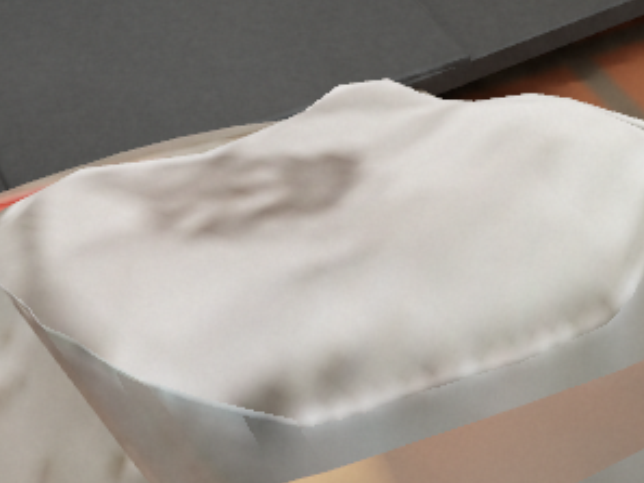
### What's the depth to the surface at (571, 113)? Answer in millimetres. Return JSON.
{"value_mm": 140}

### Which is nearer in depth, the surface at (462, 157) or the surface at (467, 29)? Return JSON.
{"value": "surface at (462, 157)"}

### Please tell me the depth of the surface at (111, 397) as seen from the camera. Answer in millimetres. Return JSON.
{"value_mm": 137}

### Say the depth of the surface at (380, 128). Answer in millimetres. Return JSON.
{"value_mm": 149}

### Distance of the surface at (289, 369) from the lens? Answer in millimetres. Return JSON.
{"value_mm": 122}

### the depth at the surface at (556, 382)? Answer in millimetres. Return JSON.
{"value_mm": 125}

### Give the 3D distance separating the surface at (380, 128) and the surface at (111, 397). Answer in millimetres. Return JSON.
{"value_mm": 43}

